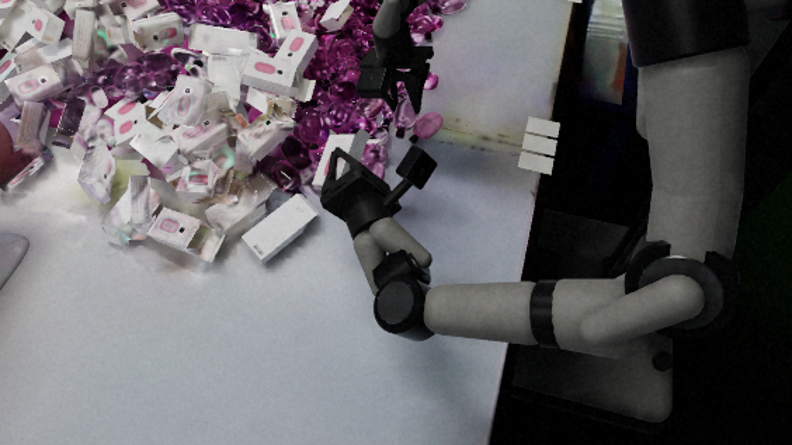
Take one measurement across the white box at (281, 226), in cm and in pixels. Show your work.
Physical size: about 11.4 cm
Opposite edges: (251, 251), (311, 203)
Size in the image = sqrt((311 - 251)^2 + (251 - 203)^2) = 77 px
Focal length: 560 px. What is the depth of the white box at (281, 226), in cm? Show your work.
Distance from the camera = focal length * physical size / size in the image = 560 * 11.4 / 77 = 82.9 cm
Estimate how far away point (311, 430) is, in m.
0.718
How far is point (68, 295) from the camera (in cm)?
82.8
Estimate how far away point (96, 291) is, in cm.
83.1
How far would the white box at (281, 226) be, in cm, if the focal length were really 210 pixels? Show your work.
Distance from the camera = focal length * physical size / size in the image = 210 * 11.4 / 77 = 31.1 cm
